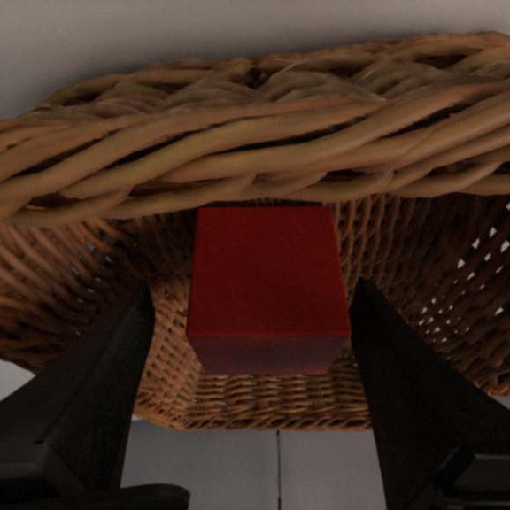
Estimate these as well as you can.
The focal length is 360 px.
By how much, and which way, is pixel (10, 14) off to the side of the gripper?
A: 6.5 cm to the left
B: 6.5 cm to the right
A
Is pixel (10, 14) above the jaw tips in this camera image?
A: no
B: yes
B
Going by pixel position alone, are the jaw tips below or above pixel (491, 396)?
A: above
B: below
A
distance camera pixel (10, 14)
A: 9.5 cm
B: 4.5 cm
A
